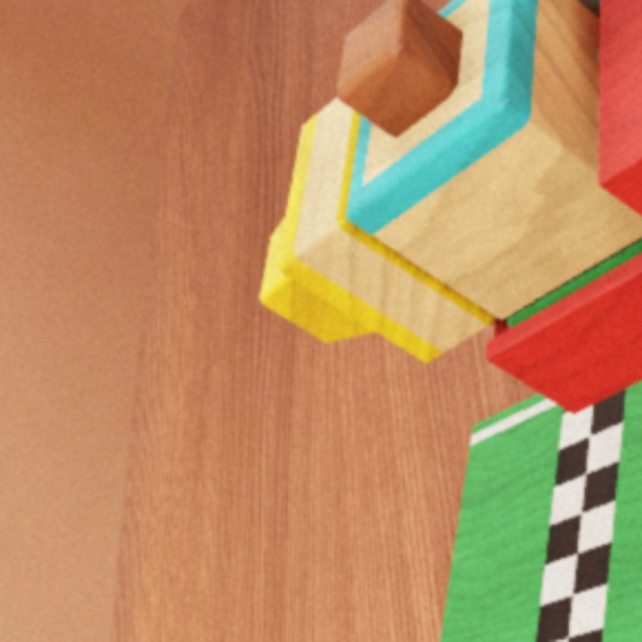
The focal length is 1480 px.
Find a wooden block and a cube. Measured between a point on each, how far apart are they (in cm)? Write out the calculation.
Wooden block: pixel (640, 244), depth ≈ 20.5 cm
Cube: pixel (534, 213), depth ≈ 20.3 cm
Difference in the image plane ≈ 1.6 cm
Depth difference = 20.5 − 20.3 = 0.2 cm
Straight-line distance = √(difference in the image plane² + depth difference²) = √(1.6² + 0.2²) = 1.6 cm
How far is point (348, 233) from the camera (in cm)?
21.2
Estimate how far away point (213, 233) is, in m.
0.788
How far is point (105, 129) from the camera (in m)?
0.921
